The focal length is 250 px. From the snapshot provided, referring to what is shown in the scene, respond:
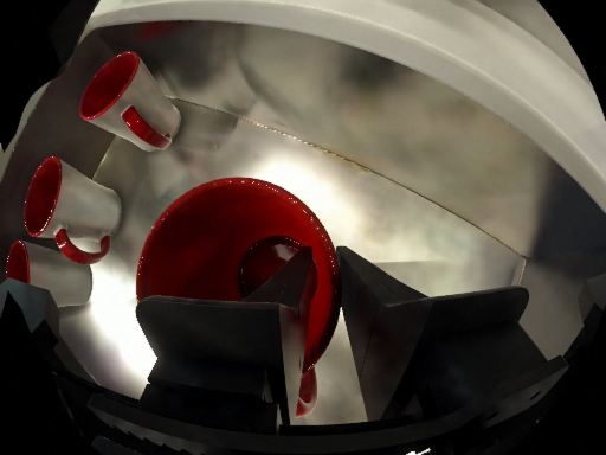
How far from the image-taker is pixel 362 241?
0.245m

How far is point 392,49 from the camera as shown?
0.331 ft

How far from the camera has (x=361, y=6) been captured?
0.305ft

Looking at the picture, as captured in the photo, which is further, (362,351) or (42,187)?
(42,187)

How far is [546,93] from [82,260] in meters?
0.392

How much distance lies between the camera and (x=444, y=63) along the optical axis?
9.2 cm

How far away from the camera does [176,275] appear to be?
11.9 centimetres

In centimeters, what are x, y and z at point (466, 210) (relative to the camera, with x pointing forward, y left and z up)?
(21.1, -15.9, 1.7)

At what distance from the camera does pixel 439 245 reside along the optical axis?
23.2 centimetres

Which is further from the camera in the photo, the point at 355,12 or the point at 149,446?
the point at 355,12

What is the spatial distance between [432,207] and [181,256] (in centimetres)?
22.9

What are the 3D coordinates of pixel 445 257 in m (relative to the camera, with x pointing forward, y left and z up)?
(0.230, -0.146, -0.031)

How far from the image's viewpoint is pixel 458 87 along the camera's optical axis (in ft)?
0.327

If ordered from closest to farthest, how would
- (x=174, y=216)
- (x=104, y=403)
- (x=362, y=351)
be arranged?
(x=104, y=403) < (x=362, y=351) < (x=174, y=216)

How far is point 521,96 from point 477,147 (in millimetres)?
55

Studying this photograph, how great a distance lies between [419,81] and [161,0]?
0.626 feet

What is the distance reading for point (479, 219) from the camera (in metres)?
0.211
